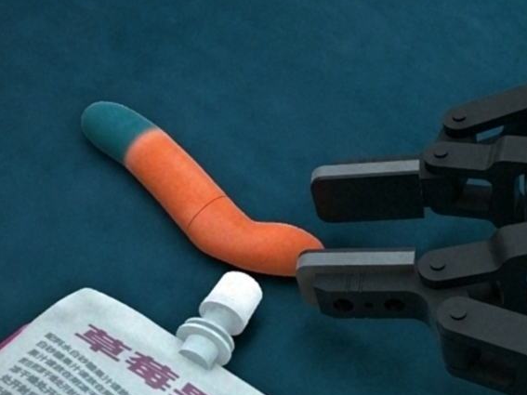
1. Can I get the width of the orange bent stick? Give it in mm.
18 millimetres.
